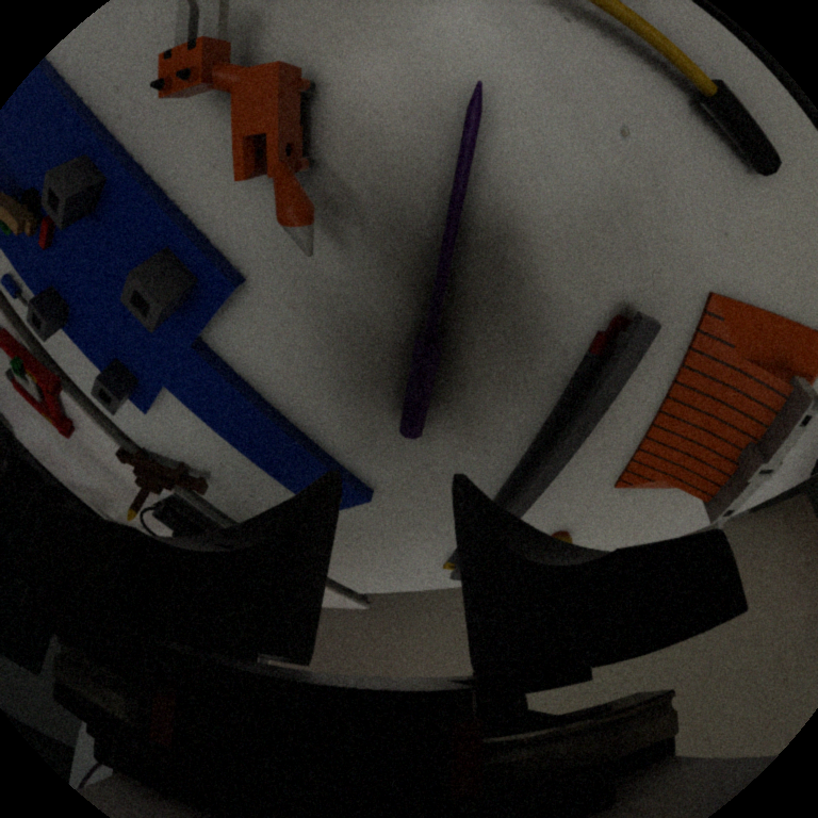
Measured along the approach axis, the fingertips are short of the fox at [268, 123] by 5.4 centimeters.
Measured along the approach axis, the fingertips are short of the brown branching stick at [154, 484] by 6.0 centimeters.
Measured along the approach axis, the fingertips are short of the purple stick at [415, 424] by 5.2 centimeters.
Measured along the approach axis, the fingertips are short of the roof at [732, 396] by 2.8 centimeters.
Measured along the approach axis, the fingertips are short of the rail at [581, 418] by 3.5 centimeters.
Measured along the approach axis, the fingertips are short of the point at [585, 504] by 4.3 centimeters.
